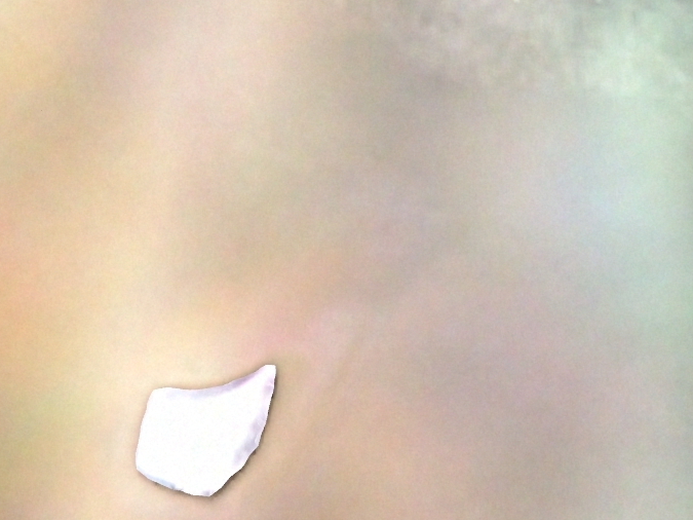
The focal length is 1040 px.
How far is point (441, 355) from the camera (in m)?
0.852
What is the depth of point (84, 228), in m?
0.903
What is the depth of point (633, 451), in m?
0.818
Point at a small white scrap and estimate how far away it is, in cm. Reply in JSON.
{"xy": [198, 446], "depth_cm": 81.2}
